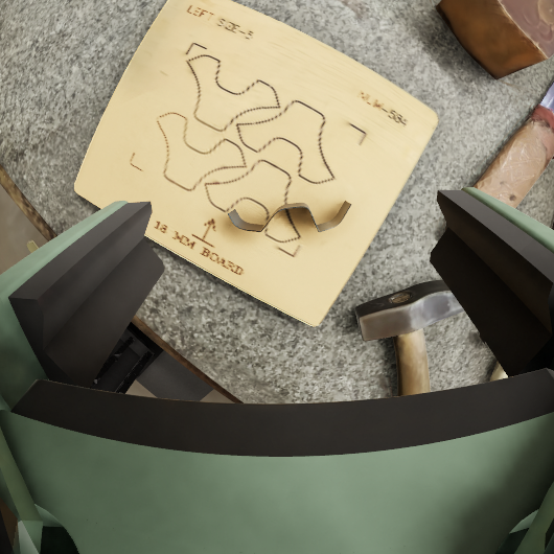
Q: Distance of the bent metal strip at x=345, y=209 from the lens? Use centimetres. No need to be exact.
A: The camera is 19 centimetres from the bent metal strip at x=345, y=209.
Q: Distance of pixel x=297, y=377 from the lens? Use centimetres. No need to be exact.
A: The camera is 27 centimetres from pixel x=297, y=377.
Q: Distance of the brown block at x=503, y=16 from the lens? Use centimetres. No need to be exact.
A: The camera is 12 centimetres from the brown block at x=503, y=16.
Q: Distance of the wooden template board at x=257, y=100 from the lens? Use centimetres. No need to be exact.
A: The camera is 19 centimetres from the wooden template board at x=257, y=100.
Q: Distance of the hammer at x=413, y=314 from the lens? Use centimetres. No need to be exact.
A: The camera is 22 centimetres from the hammer at x=413, y=314.
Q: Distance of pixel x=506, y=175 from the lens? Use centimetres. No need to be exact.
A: The camera is 19 centimetres from pixel x=506, y=175.
